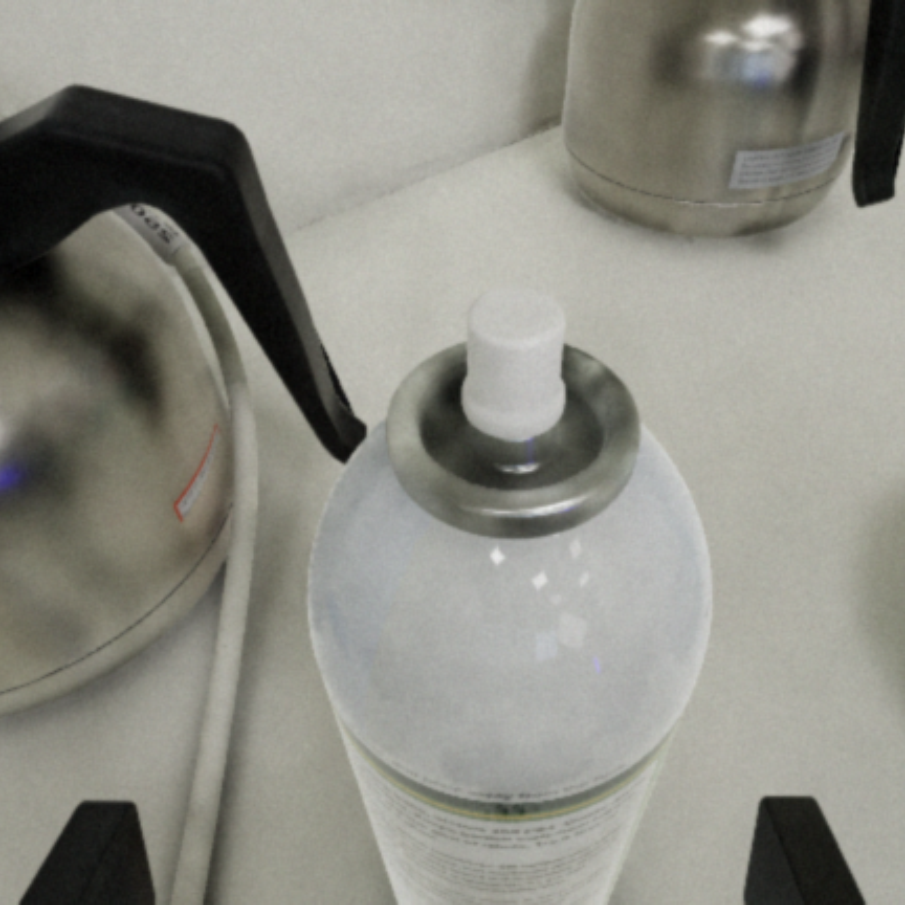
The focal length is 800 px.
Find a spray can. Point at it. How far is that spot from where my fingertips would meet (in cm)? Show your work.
Where the fingertips would meet: at (451, 779), depth ≈ 12.5 cm
Spray can: at (445, 637), depth ≈ 9.8 cm
Ahead = object depth - fingertip depth = 9.8 - 12.5 = -2.7 cm
Right of the fingertips ≈ 0.0 cm
Down from the fingertips ≈ -2.8 cm
Straight-line distance = √(ahead² + right² + down²) = √((-2.7)² + 0.0² + (-2.8)²) = 3.9 cm
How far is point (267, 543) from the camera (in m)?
0.310
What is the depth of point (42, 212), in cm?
19.9
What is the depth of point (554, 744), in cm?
10.4
